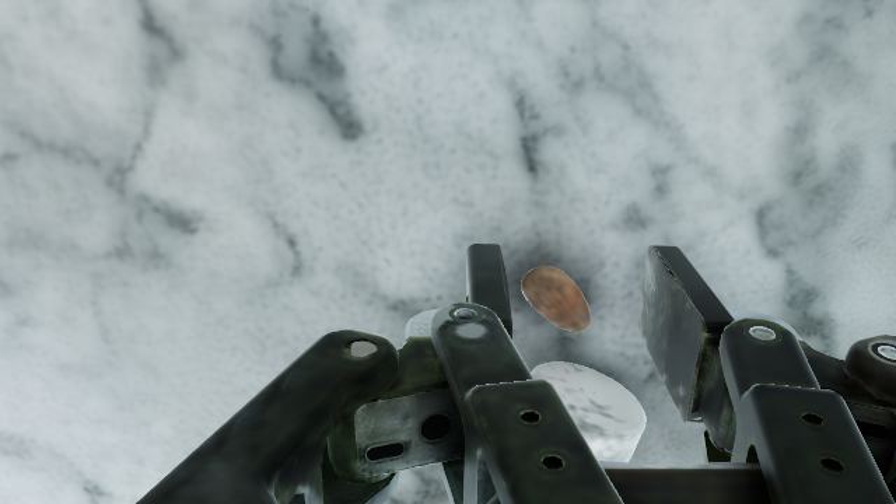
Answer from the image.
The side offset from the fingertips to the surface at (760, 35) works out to 1.5 inches to the right.
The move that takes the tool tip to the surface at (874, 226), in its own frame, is 2.8 inches to the right, 0.4 inches up and 0.3 inches forward.
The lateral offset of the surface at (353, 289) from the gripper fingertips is 2.0 inches to the left.
